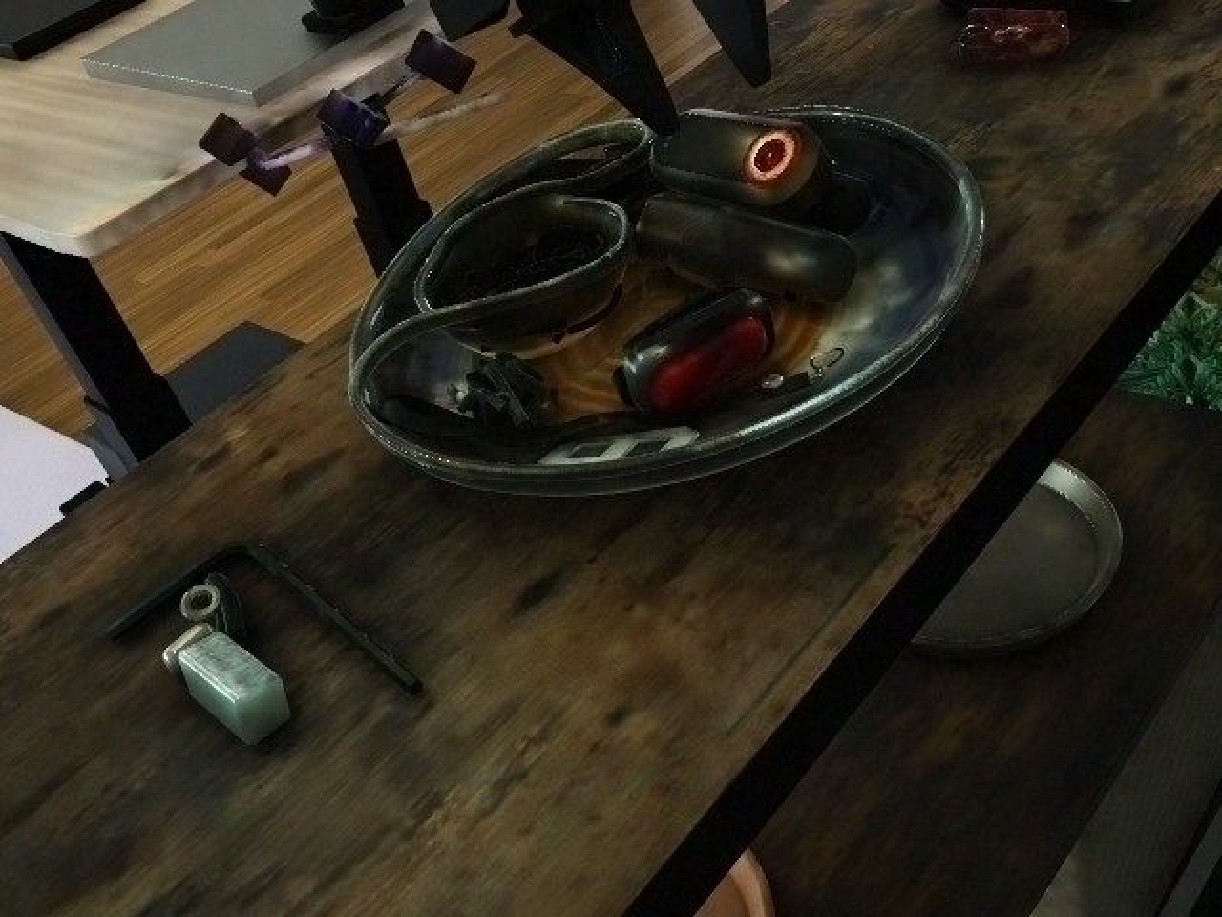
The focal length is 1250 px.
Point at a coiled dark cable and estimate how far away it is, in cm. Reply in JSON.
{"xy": [562, 255], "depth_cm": 59.1}
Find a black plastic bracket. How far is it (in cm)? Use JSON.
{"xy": [526, 396], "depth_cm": 51.7}
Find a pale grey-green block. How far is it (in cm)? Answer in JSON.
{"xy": [249, 702], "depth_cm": 42.3}
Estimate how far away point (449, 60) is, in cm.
97.9
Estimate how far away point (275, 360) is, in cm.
179.7
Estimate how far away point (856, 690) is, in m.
0.414
